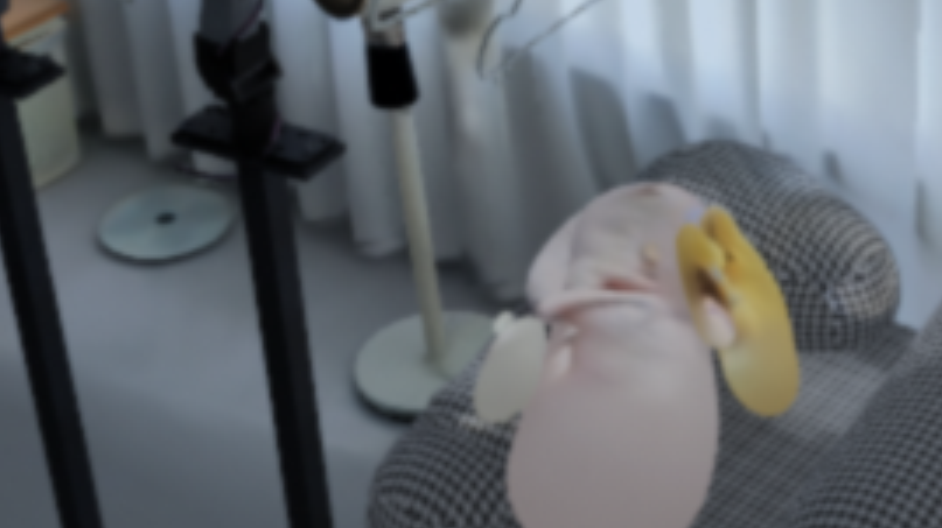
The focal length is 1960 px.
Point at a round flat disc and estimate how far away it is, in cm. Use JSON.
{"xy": [145, 232], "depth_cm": 416.5}
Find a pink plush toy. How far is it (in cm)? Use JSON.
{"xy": [642, 393], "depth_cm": 265.6}
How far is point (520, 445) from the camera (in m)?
2.637
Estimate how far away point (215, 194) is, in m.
4.299
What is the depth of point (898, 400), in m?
2.479
